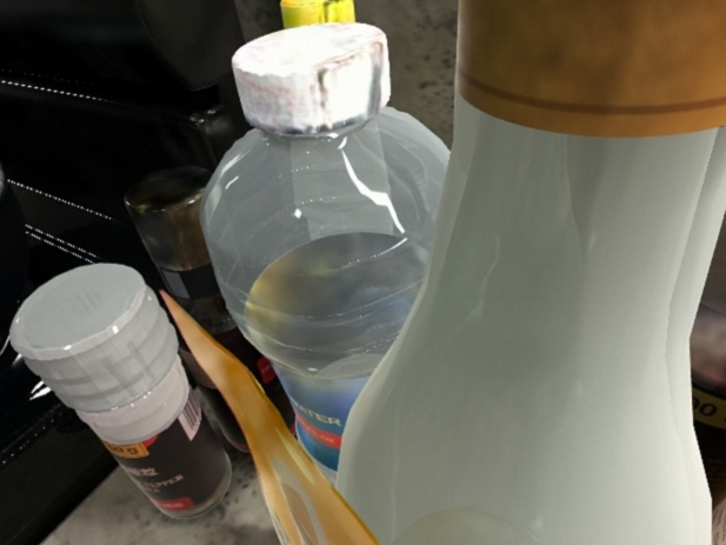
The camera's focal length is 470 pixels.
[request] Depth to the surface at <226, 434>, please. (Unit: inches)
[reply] About 10.2 in
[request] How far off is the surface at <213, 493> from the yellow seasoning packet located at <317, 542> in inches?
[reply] About 6.2 in
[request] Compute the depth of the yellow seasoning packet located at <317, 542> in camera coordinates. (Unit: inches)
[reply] About 4.1 in
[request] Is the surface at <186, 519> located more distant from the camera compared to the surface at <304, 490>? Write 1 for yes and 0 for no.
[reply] 1
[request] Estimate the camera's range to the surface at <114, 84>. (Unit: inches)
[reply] About 12.4 in
